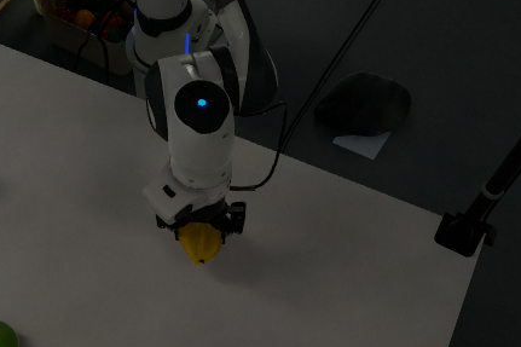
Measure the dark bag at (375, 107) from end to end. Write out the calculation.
Actual span: about 28.1 cm
Edges: (325, 94), (407, 115)
Span in pixels = sqrt((407 - 325)^2 + (115 - 94)^2) = 85 px
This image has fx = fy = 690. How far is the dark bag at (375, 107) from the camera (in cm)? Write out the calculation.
Depth = focal length * actual span / span in pixels = 690 * 28.1 / 85 = 228.1 cm
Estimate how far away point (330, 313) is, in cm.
120.7
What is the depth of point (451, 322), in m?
1.204
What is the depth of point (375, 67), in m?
2.478
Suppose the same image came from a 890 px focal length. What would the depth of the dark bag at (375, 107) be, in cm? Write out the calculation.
Depth = focal length * actual span / span in pixels = 890 * 28.1 / 85 = 294.2 cm
